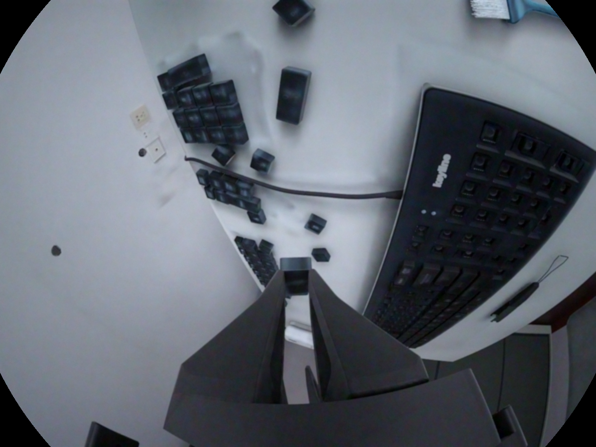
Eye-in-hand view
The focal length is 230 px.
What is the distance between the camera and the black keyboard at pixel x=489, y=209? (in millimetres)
Approximately 111 millimetres.
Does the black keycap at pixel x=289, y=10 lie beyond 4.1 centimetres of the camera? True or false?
True
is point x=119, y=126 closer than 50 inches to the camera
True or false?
True
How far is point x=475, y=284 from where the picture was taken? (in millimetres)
It's about 160 millimetres away.
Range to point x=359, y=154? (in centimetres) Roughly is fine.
Depth: 14 centimetres.
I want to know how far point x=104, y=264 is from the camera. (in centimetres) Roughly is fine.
It's about 71 centimetres away.
